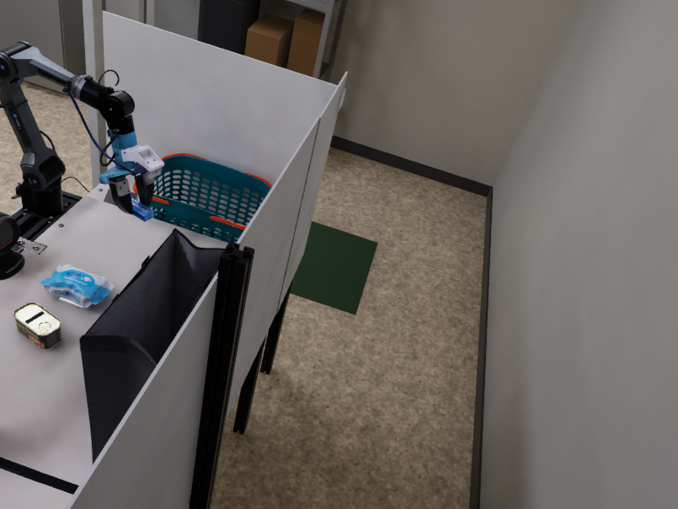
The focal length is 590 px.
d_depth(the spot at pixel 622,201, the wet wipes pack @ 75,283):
0.35 m
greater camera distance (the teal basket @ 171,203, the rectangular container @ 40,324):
the teal basket
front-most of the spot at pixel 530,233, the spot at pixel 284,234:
the spot at pixel 284,234
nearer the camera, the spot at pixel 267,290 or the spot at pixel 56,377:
the spot at pixel 56,377
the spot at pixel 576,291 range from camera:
1.79 m
